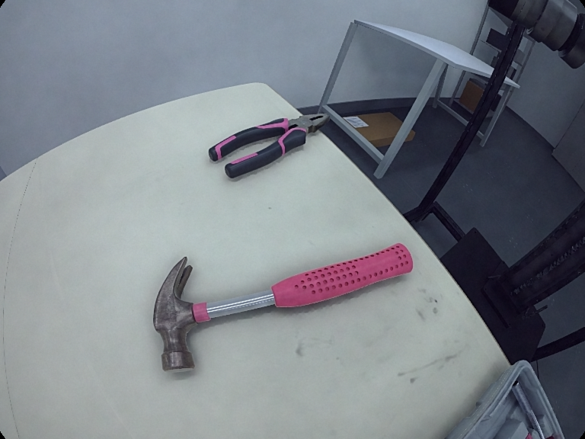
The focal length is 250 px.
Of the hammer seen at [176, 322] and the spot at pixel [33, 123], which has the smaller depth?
the hammer seen at [176, 322]
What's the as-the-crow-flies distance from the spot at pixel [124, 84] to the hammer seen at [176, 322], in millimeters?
about 1291 mm
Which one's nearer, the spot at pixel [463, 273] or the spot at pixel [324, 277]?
the spot at pixel [324, 277]
